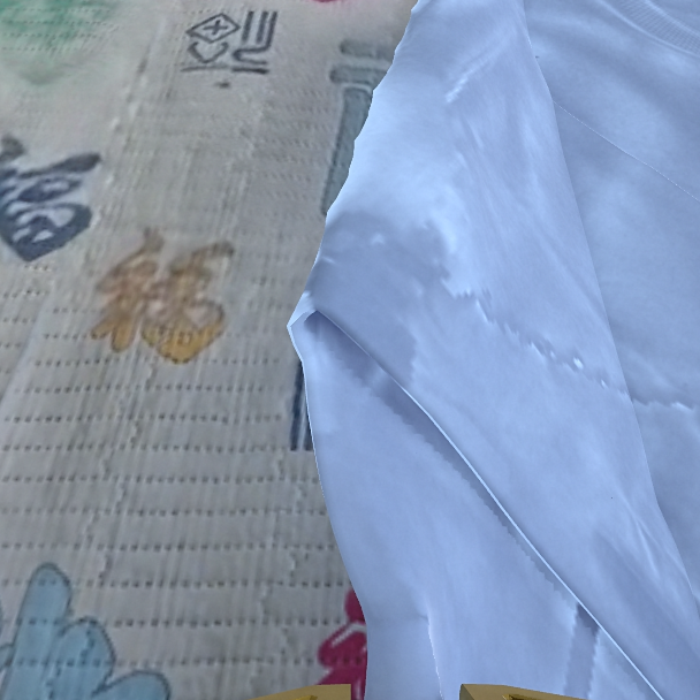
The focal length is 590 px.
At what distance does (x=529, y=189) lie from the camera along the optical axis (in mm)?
229

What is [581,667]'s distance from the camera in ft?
0.463

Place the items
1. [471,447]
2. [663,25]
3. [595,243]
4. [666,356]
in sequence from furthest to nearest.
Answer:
[663,25] → [595,243] → [666,356] → [471,447]

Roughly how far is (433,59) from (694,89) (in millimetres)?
172

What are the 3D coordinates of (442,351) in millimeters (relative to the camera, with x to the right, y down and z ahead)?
(23, 0, 142)

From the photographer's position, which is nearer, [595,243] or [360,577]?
[360,577]

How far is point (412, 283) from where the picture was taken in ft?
0.468

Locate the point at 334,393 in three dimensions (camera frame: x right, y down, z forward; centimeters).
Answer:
(-0.3, 0.9, 12.6)

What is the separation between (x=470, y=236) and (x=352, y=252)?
1.55 inches

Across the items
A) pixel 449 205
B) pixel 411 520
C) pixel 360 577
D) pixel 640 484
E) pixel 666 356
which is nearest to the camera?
pixel 360 577

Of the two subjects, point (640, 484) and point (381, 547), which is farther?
point (640, 484)

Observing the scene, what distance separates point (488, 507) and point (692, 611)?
86 millimetres

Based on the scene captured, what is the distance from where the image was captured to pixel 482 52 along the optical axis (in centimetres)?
24.2

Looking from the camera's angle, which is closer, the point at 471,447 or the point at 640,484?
the point at 471,447

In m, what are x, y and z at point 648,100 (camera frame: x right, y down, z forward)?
(0.153, -0.127, 0.300)

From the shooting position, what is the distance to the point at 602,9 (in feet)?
1.088

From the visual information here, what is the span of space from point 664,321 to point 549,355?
0.081 m

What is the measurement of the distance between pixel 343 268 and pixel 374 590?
7.3 centimetres

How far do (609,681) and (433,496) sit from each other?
7.3 cm

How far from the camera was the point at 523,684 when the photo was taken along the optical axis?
125 millimetres

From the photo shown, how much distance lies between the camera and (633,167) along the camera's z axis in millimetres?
271

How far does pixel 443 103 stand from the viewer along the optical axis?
0.195m

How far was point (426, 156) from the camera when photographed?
0.170 meters
